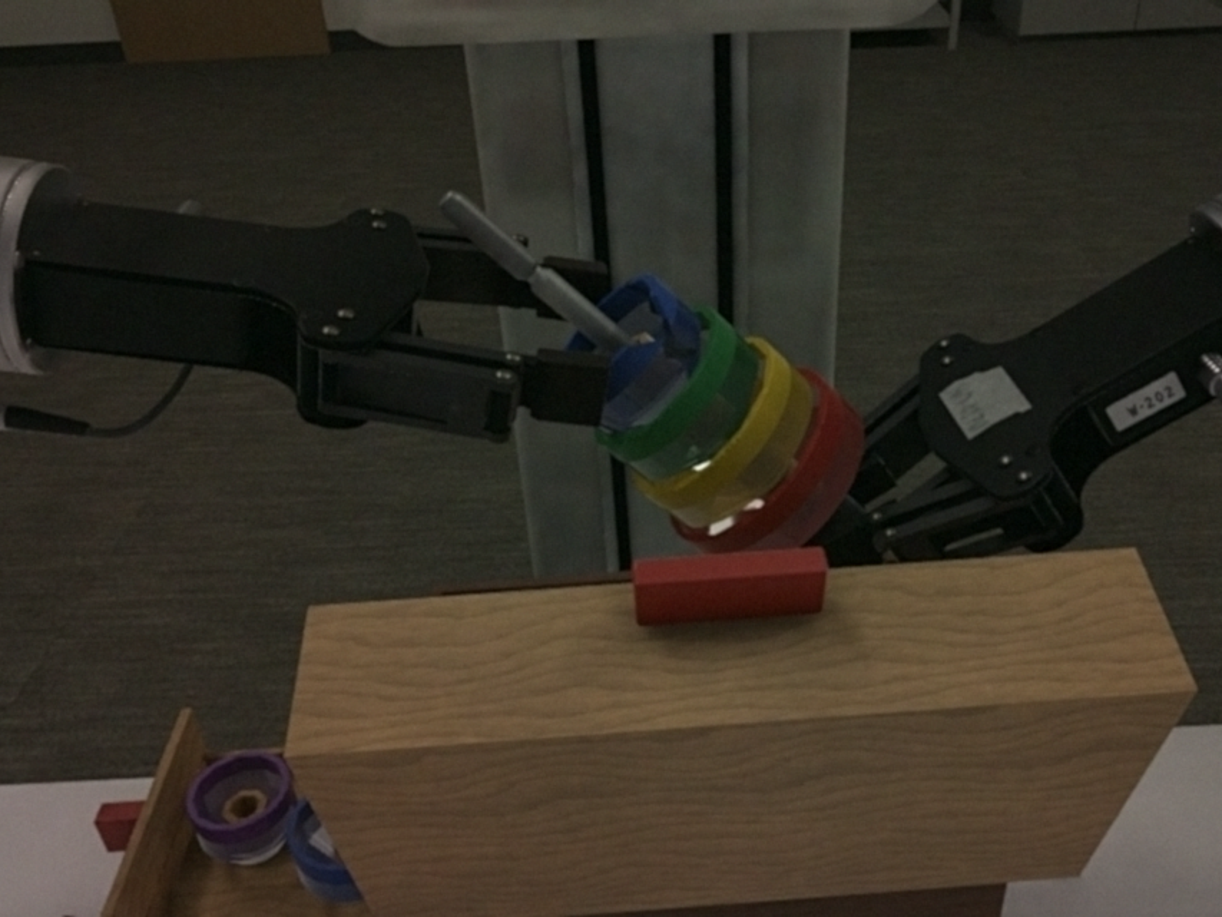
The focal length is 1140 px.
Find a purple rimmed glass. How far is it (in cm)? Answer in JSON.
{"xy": [237, 830], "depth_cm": 41.6}
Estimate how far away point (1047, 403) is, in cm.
33.2
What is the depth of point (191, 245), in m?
0.308
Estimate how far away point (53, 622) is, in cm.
182.6
